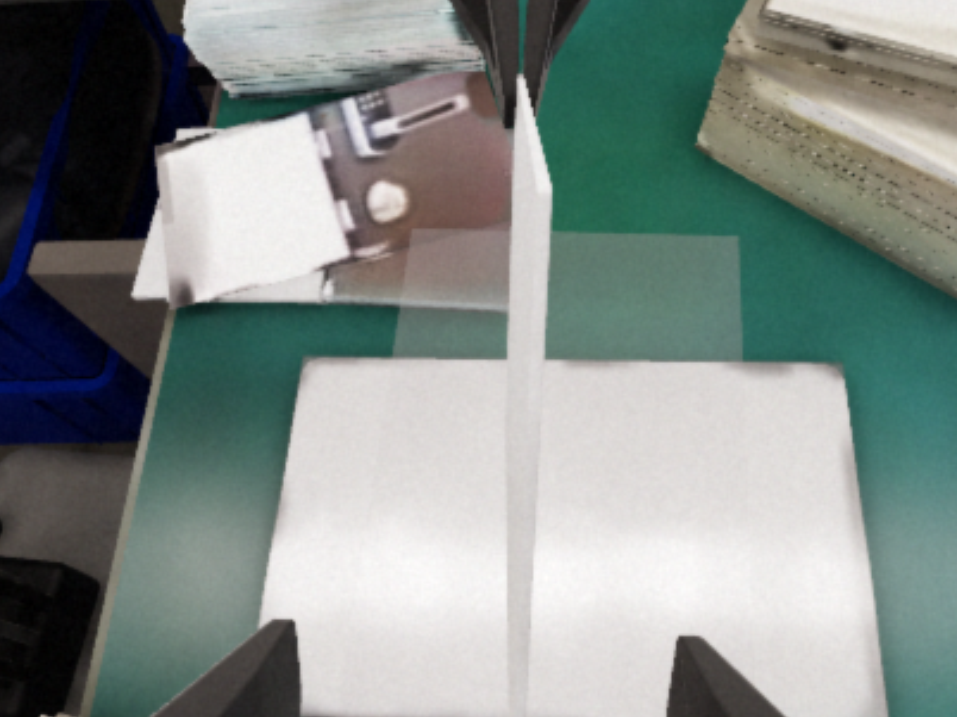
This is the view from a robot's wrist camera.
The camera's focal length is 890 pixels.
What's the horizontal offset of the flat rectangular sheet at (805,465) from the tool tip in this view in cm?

13.4 cm to the right

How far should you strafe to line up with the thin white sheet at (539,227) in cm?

0.6 cm to the right

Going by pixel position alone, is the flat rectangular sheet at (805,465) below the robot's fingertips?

no

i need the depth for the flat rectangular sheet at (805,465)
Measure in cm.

about 39.1 cm

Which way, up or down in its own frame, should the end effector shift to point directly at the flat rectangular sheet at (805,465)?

down

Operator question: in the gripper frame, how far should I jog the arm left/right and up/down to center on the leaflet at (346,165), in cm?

8.8 cm to the left; 2.6 cm down

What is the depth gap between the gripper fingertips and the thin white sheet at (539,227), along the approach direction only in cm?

about 2.2 cm

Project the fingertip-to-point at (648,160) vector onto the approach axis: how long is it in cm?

about 40.8 cm

